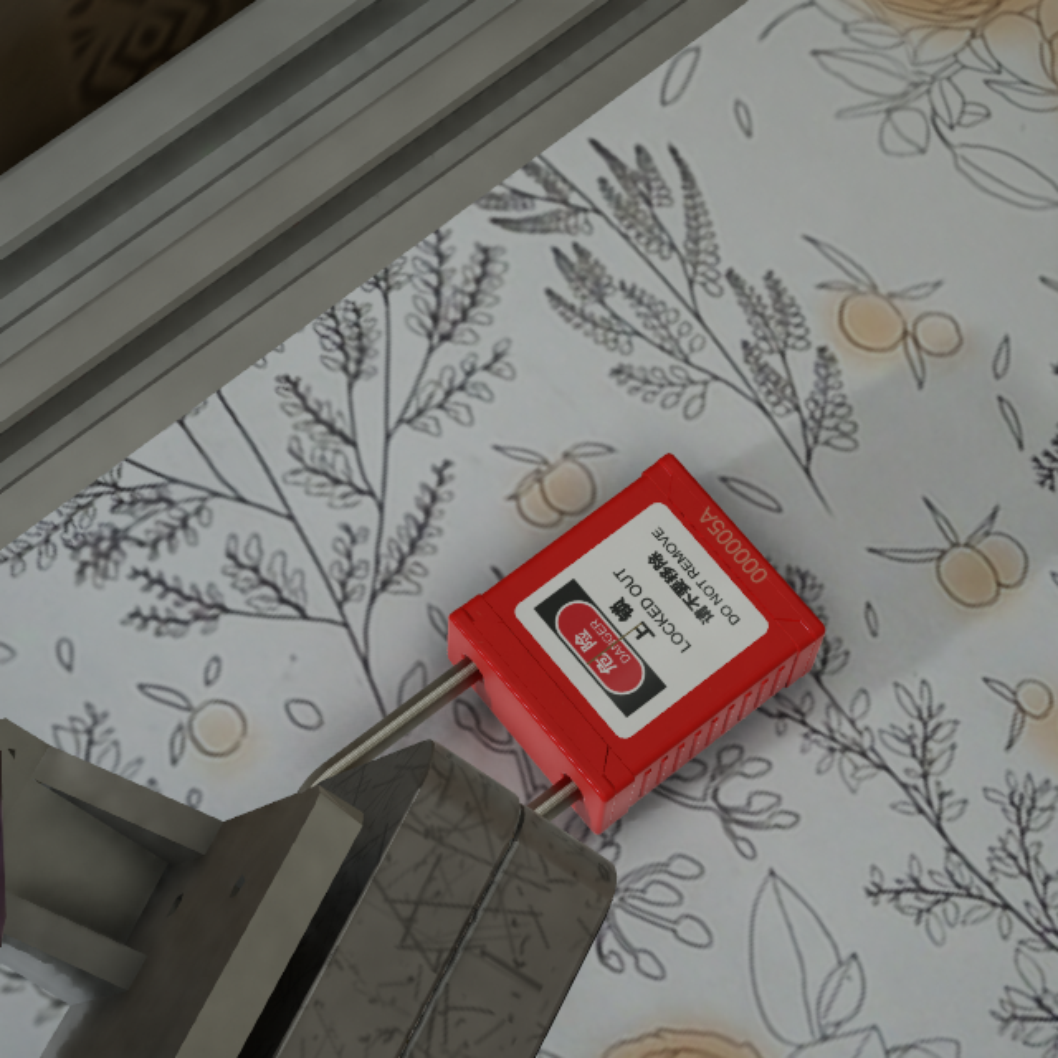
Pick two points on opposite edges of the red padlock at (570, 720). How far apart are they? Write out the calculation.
Real span ≈ 4.0 cm
Opposite edges: (474, 597), (635, 803)
Span in pixels = sqrt((635 - 474)^2 + (803 - 597)^2) = 261 px
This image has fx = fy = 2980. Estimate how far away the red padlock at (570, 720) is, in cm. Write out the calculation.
Depth = focal length * real span / span in pixels = 2980 * 4.0 / 261 = 45.7 cm
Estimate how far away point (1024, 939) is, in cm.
46.6
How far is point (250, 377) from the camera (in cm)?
49.7
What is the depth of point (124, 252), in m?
0.543
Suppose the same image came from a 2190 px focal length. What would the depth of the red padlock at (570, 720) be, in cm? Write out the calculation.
Depth = focal length * real span / span in pixels = 2190 * 4.0 / 261 = 33.6 cm
